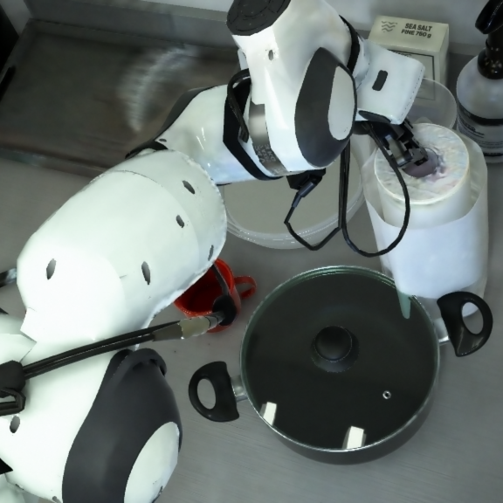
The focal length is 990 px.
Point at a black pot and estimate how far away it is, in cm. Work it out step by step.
Pixel: (462, 341)
Edge pixels: (454, 291), (472, 352)
Span in pixels = sqrt((472 - 454)**2 + (352 - 291)**2) = 64 px
Real span ~ 8.1 cm
Depth = focal length * real span / span in pixels = 990 * 8.1 / 64 = 125.3 cm
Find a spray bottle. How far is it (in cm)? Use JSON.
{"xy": [499, 124], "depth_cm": 132.7}
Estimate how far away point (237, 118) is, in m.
0.913
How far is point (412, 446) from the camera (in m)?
1.266
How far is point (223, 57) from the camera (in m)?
1.613
